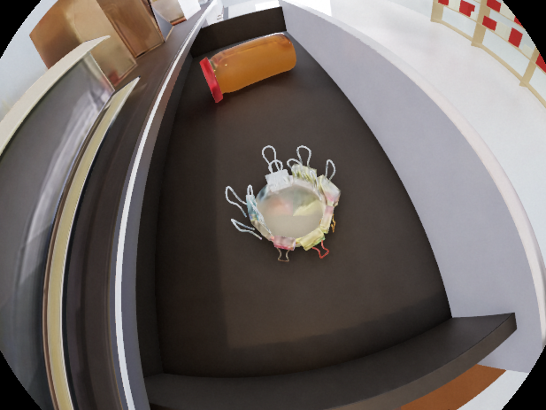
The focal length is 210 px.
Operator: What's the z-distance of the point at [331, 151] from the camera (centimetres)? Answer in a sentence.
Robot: The point at [331, 151] is at a depth of 21.2 cm.
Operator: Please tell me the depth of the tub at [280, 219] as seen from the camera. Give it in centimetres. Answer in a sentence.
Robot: The camera sees the tub at [280, 219] at a depth of 18.7 cm.
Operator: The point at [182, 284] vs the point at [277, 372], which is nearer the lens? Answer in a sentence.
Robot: Between the point at [182, 284] and the point at [277, 372], the lens is nearest to the point at [277, 372].
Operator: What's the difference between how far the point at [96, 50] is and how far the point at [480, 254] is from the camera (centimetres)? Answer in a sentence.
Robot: In this image, the point at [96, 50] is behind the point at [480, 254] by roughly 5.2 cm.
